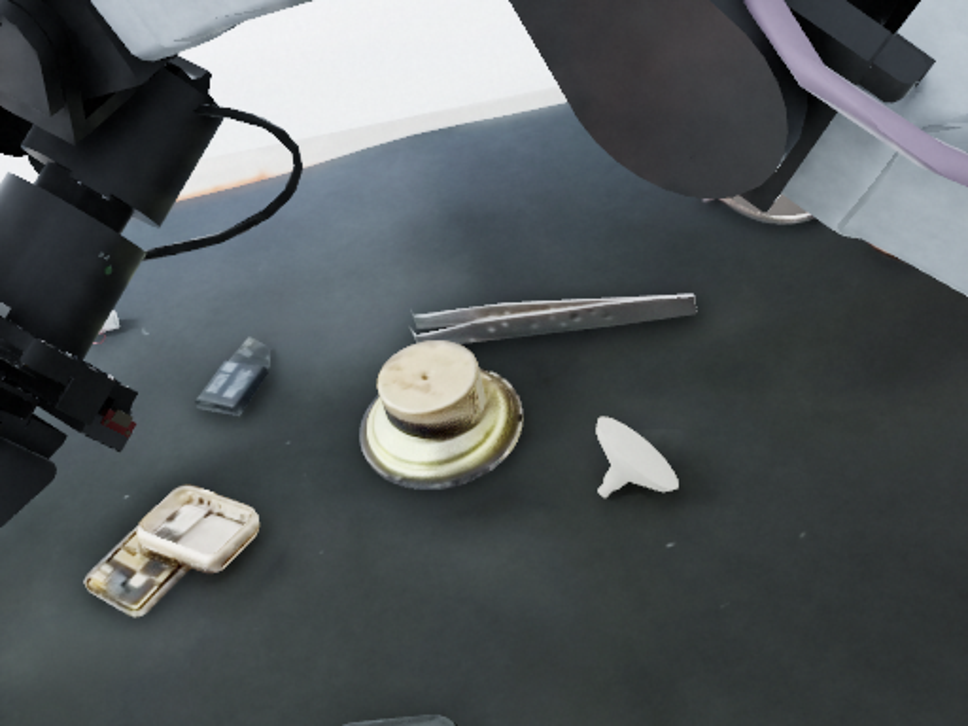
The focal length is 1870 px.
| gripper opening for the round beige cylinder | 6cm |
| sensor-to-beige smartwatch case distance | 72cm |
